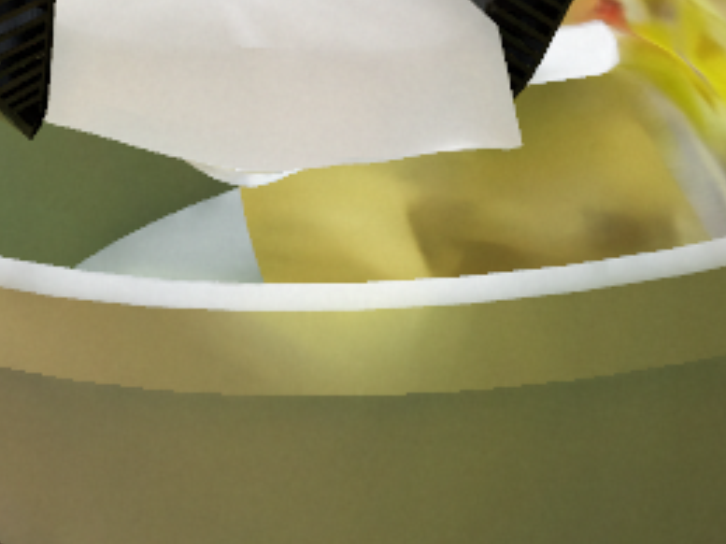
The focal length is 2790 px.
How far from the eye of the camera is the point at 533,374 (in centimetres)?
41.9

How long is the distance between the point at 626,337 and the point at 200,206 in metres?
0.254

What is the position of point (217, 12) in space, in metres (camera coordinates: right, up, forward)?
(-0.026, 0.046, 0.494)

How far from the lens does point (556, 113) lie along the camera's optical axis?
54.3 centimetres

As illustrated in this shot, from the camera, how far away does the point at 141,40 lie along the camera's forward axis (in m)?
0.480

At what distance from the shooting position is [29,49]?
1.549ft

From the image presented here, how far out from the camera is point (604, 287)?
41.5 centimetres

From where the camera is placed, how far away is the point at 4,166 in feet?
2.039

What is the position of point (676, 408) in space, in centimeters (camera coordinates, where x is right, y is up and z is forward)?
(4.8, -2.1, 43.8)

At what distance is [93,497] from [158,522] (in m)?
0.012

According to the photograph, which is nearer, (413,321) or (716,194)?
(413,321)

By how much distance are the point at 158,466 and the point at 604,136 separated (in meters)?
0.128

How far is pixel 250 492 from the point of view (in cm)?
45.4

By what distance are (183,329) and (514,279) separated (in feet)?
0.166

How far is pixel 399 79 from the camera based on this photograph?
1.599 ft

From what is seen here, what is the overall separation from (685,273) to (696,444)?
0.133 feet

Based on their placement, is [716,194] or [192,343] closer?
[192,343]

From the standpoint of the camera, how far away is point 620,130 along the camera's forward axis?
21.18 inches

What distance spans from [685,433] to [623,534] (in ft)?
0.082

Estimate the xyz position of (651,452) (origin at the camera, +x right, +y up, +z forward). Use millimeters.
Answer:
(45, -28, 445)
